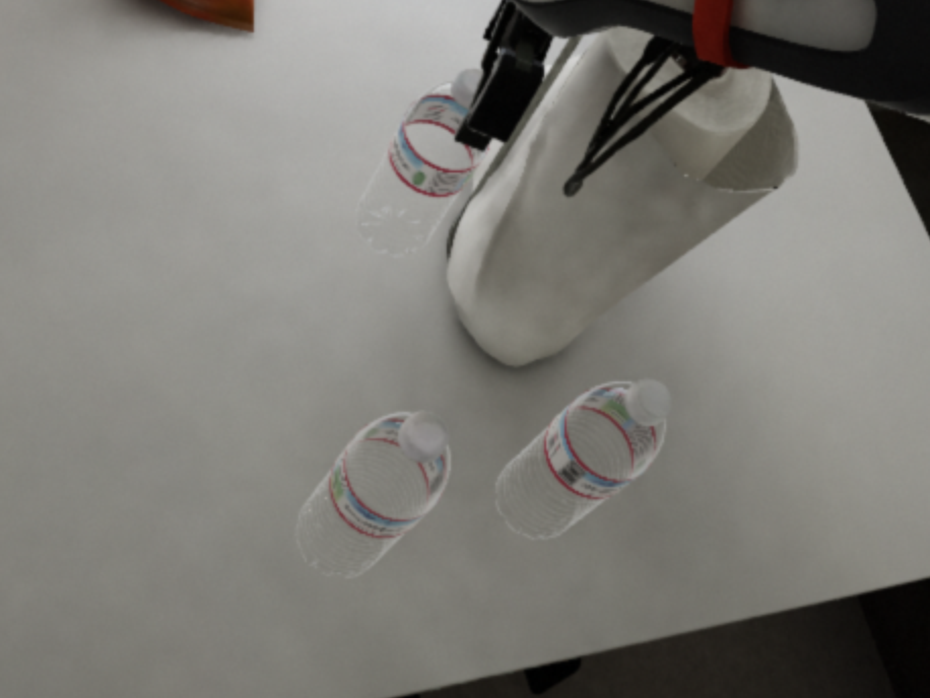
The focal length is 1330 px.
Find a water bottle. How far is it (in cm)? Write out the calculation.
Location: (557, 459)
Endpoints: (547, 428), (608, 497)
Apparent span = sqrt((608 - 547)**2 + (497 - 428)**2) = 92 px
Real span ~ 6.0 cm
Depth = focal length * real span / apparent span = 1330 * 6.0 / 92 = 86.7 cm
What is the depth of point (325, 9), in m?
1.15
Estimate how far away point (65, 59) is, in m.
1.04
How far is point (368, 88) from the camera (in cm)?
112.2
